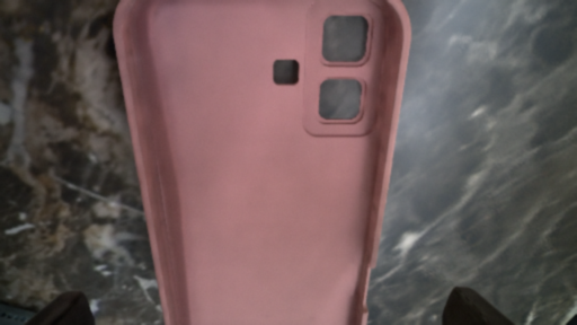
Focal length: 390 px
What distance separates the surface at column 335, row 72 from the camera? 4.4 inches
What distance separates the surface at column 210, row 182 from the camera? 4.9 inches
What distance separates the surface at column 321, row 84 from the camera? 4.6 inches
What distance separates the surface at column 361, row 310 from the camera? 5.8 inches
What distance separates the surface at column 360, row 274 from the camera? 5.7 inches
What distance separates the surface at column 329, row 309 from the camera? 6.0 inches
